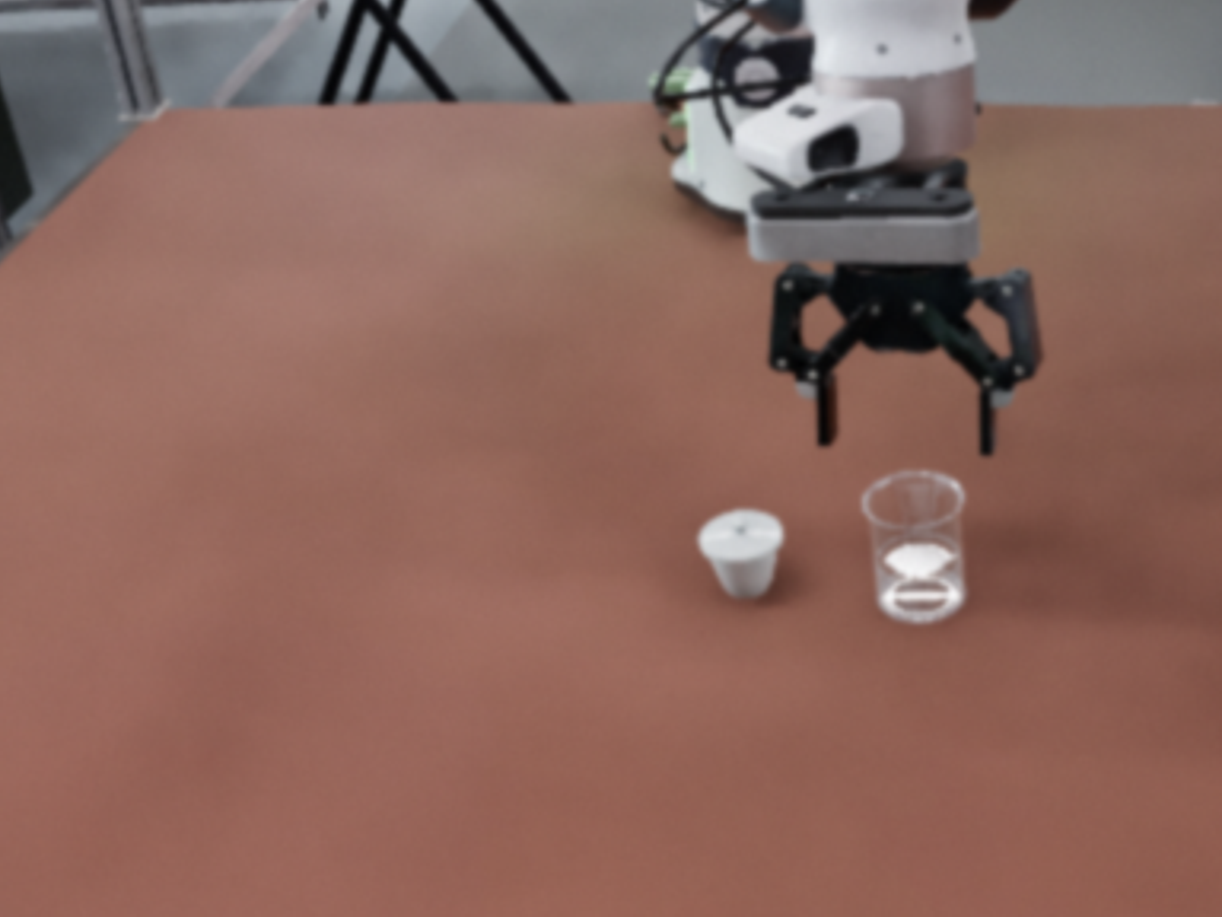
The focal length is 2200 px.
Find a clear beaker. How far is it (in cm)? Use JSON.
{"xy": [914, 507], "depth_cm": 131.7}
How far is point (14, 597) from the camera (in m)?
1.473
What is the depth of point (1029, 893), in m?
1.106
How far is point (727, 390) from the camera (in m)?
1.558
